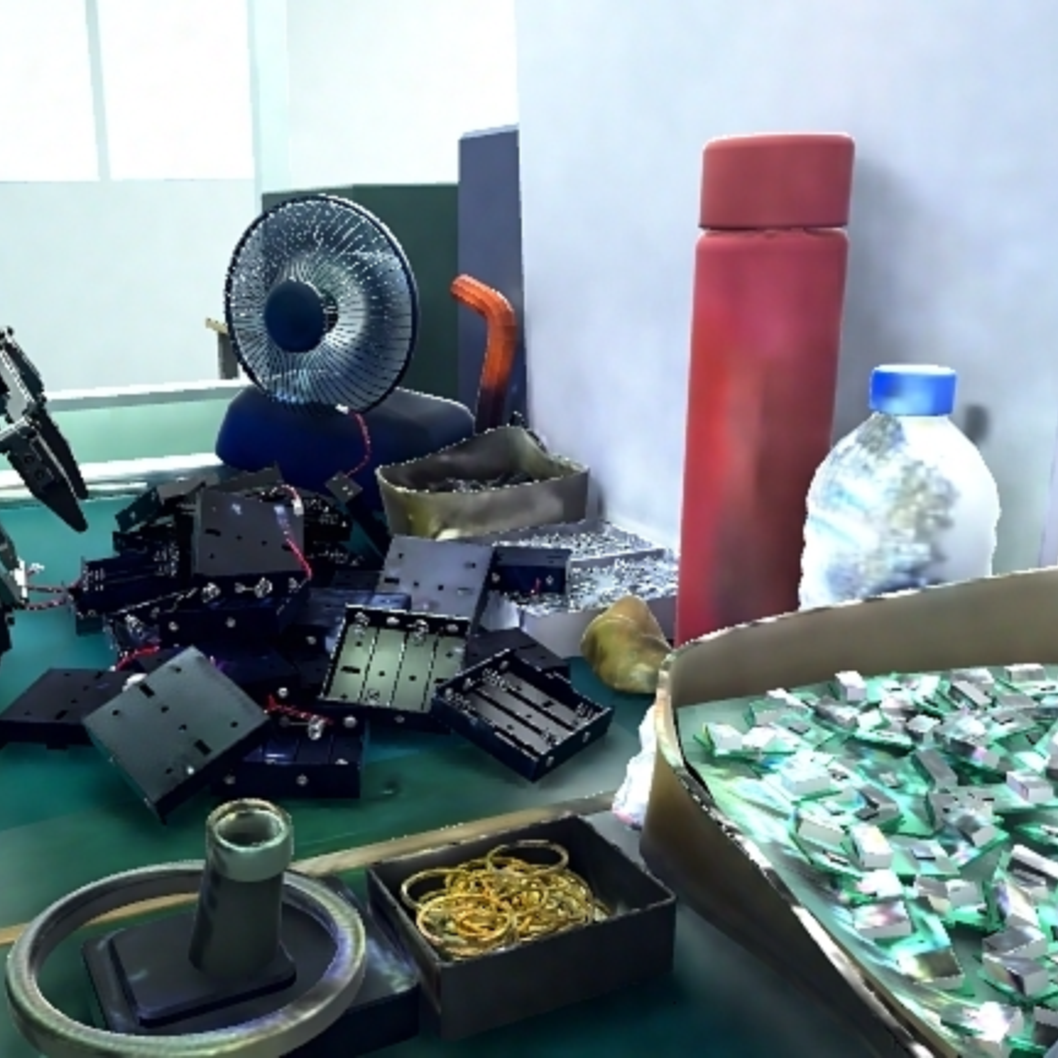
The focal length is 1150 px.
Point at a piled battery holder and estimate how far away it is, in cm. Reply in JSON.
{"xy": [263, 591], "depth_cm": 60.4}
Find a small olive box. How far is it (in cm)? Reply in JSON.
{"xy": [488, 483], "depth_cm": 86.8}
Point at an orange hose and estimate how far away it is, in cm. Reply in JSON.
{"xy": [495, 312], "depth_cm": 88.8}
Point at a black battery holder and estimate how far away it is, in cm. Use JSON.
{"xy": [40, 699], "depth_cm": 54.3}
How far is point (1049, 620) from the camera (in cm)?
45.5
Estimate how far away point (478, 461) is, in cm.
87.6
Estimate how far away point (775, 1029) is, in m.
0.338
